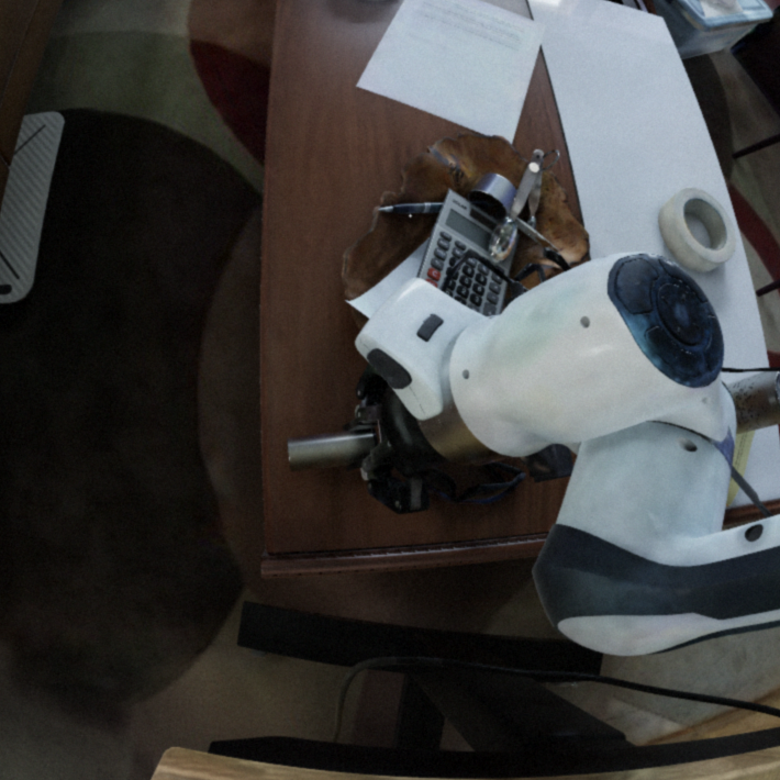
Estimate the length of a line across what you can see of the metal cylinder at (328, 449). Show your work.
Real size ~ 7.7 cm
Edge pixels: (289, 454), (374, 444)
Size in pixels = sqrt((374 - 289)**2 + (454 - 444)**2) = 86 px
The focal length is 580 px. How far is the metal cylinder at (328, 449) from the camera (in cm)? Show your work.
Depth = focal length * real size / size in pixels = 580 * 7.7 / 86 = 51.9 cm
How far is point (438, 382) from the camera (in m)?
0.335
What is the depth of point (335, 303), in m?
0.606
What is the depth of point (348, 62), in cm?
67.3
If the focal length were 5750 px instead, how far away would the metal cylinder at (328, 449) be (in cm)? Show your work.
Depth = focal length * real size / size in pixels = 5750 * 7.7 / 86 = 514.8 cm
